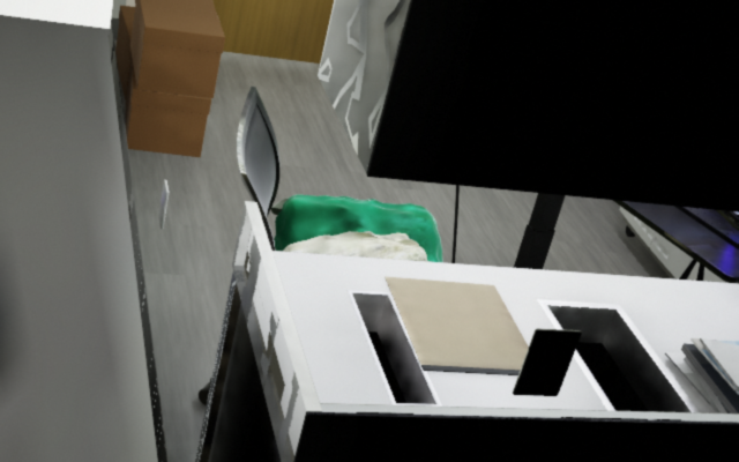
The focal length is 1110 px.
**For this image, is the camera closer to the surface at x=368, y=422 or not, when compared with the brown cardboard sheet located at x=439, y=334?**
Yes.

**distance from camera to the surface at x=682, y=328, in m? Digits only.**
2.22

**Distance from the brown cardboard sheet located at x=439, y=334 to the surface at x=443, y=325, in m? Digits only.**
0.04

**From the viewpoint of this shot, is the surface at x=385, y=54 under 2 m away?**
Yes.

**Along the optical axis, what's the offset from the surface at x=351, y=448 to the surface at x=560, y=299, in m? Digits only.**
0.60

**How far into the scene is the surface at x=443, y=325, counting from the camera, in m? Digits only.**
2.02

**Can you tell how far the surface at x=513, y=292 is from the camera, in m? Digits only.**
2.19

